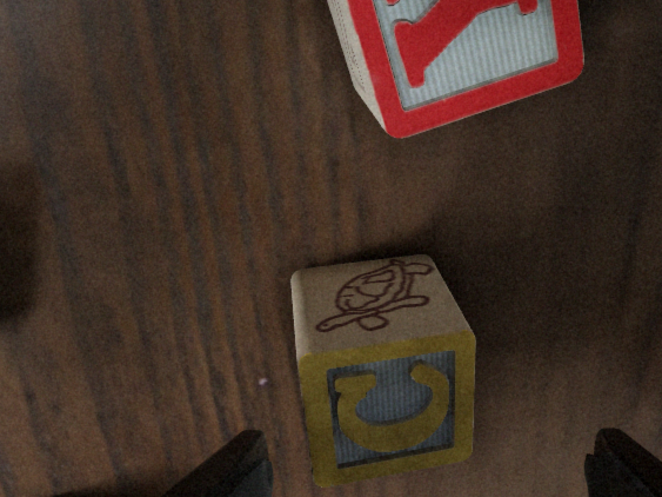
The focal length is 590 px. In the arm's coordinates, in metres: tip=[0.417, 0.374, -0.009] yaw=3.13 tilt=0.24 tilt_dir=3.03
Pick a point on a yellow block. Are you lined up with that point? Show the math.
Yellow block: at (403, 333)
Where the gripper would land: (418, 424)
Error right in the image ≈ -0.002 m
Error up in the image ≈ 0.018 m
Image right, in the arm's axes = (cos(yaw), sin(yaw)) = (cos(3.13), sin(3.13)) = (-1.000, 0.012)
Image up, in the arm's axes = (-sin(yaw), cos(yaw)) = (-0.012, -1.000)
Move = error right · image right + error up · image up = -0.002 · (-1.000, 0.012) + 0.018 · (-0.012, -1.000) = (0.002, -0.018) m
Target = tip + move = (0.417, 0.374) + (0.002, -0.018) = (0.419, 0.356) m
Distance to move = √(0.002² + (-0.018)²) = 0.018 m
Lined up (within 0.02 m)? 0.018 < 0.02, so yes
